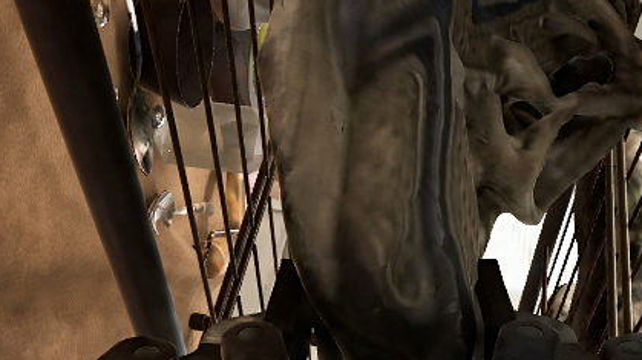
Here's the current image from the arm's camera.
* **the spoon located at (135, 129) depth from viewpoint (cm):** 59.0
* **lateral move to align with the spoon located at (135, 129) (cm; count left as positive):** 17.9
